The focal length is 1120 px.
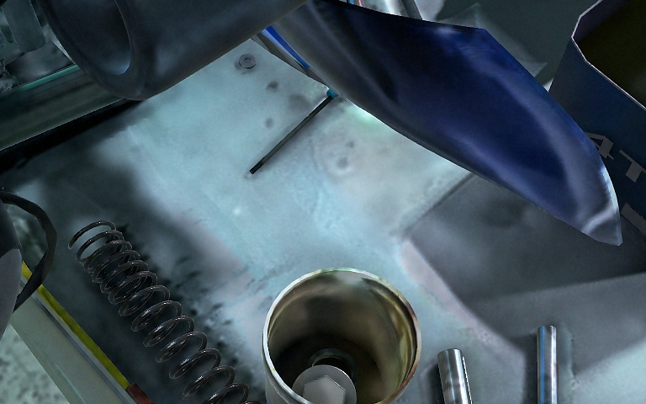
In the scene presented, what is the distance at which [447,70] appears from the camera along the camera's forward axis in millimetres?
429

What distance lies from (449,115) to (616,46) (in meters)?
0.360

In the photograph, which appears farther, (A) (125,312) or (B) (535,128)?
(A) (125,312)

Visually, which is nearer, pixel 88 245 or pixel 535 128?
pixel 535 128

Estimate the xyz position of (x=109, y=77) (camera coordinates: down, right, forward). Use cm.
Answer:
(-3.2, -5.5, 28.7)

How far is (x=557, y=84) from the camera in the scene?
0.770 meters

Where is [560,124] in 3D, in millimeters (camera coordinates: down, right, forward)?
(-32, 98, 458)

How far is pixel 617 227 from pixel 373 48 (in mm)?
160

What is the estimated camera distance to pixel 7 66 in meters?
0.822

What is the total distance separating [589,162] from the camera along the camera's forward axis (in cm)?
47.6

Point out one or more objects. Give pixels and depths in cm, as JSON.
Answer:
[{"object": "dark coil spring", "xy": [170, 326], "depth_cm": 72.6}, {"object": "long silver rod", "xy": [451, 369], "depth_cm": 71.6}, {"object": "blue handled screwdriver", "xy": [270, 154], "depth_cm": 80.3}, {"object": "silver metal rod", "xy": [552, 335], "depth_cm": 73.9}]

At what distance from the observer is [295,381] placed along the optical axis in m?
0.684

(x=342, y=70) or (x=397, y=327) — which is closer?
(x=342, y=70)

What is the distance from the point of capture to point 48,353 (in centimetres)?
82.0

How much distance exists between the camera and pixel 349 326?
72.2 centimetres

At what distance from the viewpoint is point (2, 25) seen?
0.783 metres

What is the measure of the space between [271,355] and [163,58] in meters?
0.453

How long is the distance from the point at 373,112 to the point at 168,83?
0.668ft
